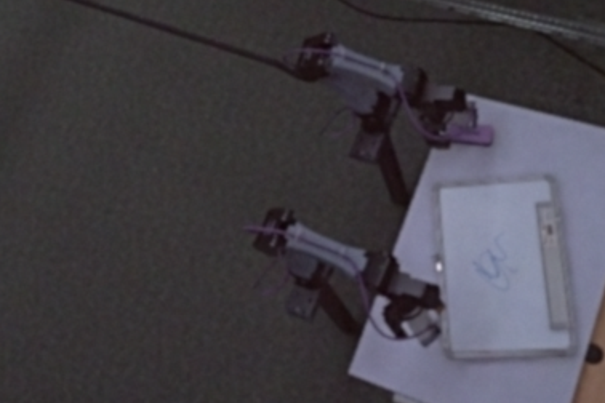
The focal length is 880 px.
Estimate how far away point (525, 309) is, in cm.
209.0
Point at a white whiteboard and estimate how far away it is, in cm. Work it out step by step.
Position in the image: (509, 288)
Edge pixels: (494, 177), (510, 357)
Size in the image = √((510 − 494)² + (357 − 177)²) = 181 px
Real size ≈ 45.3 cm
Distance from the camera = focal length × real size ÷ size in the image = 880 × 45.3 ÷ 181 = 220.2 cm
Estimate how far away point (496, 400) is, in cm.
203.9
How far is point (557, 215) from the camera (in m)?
2.15
